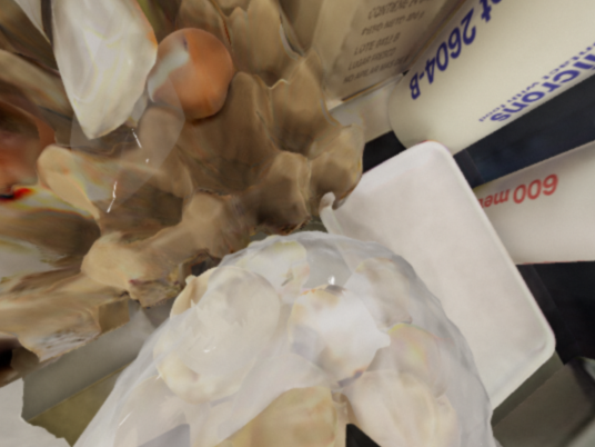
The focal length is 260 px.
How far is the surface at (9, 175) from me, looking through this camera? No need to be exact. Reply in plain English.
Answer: That's 5 inches.
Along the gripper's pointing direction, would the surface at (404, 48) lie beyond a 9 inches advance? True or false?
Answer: False.
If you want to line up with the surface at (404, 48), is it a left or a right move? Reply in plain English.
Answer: I'd say right.
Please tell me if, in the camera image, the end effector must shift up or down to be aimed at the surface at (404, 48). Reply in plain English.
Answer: Looks like up.
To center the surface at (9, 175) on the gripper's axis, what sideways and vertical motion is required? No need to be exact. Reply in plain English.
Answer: Move the gripper 5 inches to the left and 4 inches up.
